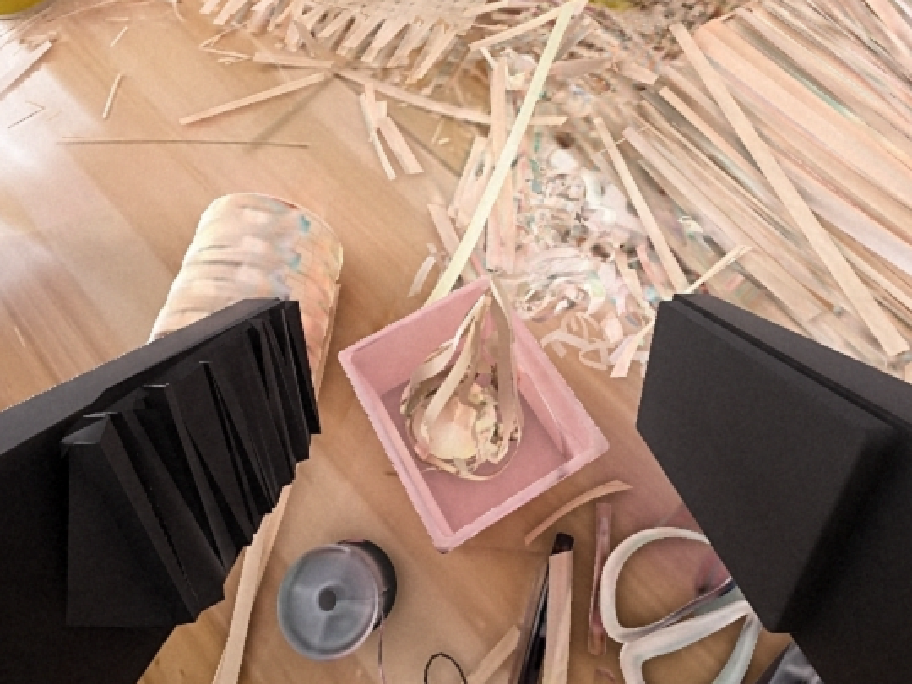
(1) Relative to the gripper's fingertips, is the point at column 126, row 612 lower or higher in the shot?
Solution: Lower.
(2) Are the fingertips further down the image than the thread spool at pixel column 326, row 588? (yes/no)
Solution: No.
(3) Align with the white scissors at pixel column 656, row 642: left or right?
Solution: Right.
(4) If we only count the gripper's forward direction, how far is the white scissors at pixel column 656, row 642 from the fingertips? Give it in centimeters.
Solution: 5.5 cm.
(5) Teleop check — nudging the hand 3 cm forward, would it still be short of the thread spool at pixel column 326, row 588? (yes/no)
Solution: Yes.
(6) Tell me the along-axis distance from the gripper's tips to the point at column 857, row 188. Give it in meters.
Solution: 0.258 m.
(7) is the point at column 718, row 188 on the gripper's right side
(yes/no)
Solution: Yes.
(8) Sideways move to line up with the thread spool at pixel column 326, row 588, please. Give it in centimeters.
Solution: Left: 7.0 cm.
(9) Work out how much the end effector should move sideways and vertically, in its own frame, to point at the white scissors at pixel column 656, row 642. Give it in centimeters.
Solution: Right: 9.0 cm / down: 17.3 cm.
